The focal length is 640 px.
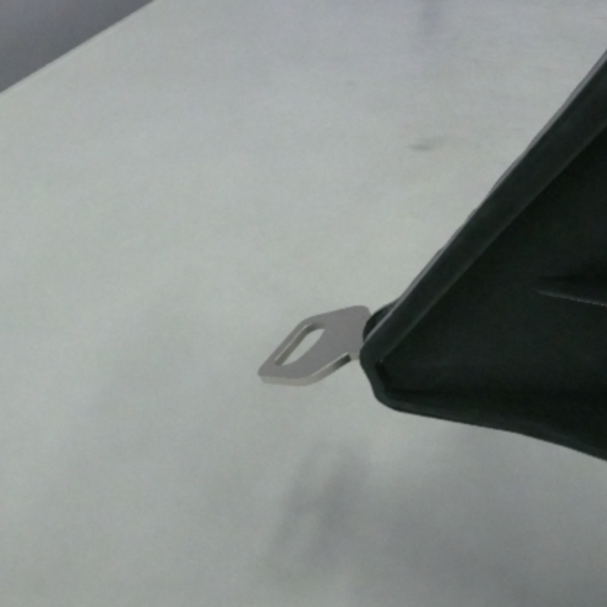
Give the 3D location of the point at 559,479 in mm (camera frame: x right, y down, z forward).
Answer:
(68, 47, 166)

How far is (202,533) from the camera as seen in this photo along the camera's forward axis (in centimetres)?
15.3

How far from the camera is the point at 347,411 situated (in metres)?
0.186

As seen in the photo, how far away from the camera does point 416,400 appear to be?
0.339 feet

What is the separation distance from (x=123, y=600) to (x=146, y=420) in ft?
0.183

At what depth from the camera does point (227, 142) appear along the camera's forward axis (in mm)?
346

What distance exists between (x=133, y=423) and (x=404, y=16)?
1.575ft

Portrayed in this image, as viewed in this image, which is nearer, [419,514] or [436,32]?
[419,514]

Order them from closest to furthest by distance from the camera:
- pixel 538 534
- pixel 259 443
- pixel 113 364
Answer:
pixel 538 534
pixel 259 443
pixel 113 364

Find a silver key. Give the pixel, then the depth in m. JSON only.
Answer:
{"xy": [340, 334], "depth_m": 0.121}

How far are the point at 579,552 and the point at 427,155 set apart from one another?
0.227m

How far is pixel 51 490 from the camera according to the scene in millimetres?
164

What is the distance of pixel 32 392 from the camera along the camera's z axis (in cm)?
19.4

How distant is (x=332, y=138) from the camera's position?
350 millimetres

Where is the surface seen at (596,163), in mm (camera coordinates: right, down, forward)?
(32, -15, 72)

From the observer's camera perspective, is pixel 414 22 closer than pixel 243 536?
No

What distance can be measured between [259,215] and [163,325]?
8.2cm

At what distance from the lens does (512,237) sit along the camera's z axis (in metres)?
0.082
